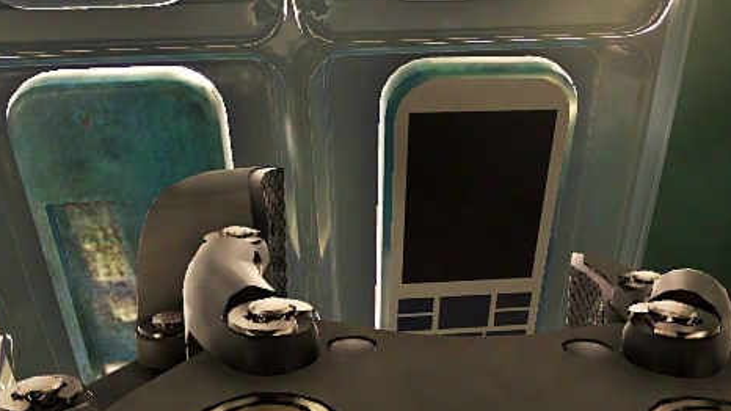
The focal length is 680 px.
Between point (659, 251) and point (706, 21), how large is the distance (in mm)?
78

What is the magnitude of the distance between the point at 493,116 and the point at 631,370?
0.12 metres

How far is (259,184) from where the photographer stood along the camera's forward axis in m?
0.12

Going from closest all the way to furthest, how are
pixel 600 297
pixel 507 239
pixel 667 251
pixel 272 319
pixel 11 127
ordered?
pixel 272 319
pixel 600 297
pixel 11 127
pixel 507 239
pixel 667 251

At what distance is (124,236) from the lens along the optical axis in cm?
18.9

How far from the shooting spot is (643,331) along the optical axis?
0.07 metres

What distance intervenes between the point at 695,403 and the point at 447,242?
135 mm

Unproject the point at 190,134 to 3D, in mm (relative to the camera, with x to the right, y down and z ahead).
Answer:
(-44, -18, 172)

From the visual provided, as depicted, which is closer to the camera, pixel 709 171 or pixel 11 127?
pixel 11 127

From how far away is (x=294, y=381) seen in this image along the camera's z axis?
6.6cm

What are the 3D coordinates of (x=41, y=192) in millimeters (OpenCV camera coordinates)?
(-84, -4, 177)

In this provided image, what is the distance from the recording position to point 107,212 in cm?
18.5

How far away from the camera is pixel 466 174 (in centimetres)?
18.5

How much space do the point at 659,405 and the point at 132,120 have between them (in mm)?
142

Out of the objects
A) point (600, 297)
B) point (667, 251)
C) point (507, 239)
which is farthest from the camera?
point (667, 251)

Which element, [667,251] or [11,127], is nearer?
[11,127]

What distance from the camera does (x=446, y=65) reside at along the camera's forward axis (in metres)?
0.17

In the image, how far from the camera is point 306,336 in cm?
6.9

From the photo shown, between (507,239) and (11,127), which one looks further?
(507,239)

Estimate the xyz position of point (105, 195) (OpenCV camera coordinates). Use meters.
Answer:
(-0.068, -0.003, 0.179)

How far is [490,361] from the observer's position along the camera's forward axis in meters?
0.07

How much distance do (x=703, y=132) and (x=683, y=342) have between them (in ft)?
0.52
